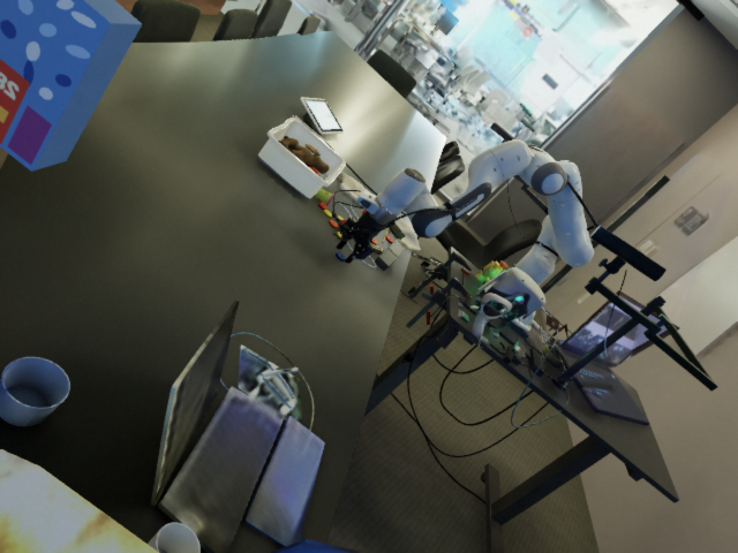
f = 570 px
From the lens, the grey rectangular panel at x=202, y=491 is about 89.1 cm away.
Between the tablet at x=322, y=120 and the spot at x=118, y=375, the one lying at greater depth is the tablet at x=322, y=120.
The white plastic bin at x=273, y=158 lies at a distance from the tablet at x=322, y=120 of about 72.6 cm.
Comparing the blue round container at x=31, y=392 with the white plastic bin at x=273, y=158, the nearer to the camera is the blue round container.
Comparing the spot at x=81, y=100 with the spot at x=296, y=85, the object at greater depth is the spot at x=296, y=85.
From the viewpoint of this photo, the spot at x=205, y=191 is 155.8 cm away.
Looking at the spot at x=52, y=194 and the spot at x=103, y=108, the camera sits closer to the spot at x=52, y=194.
